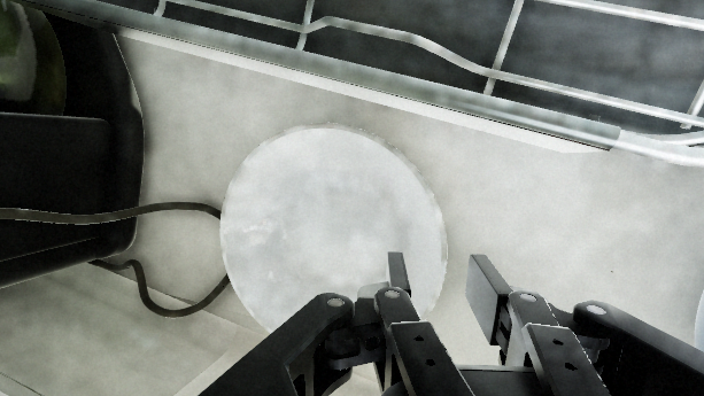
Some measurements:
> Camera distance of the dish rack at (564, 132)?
91 millimetres
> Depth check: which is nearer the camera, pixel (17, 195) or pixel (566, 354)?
pixel (566, 354)
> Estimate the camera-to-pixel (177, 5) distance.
228 millimetres
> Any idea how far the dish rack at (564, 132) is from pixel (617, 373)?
78 millimetres
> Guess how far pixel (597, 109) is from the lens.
162 millimetres
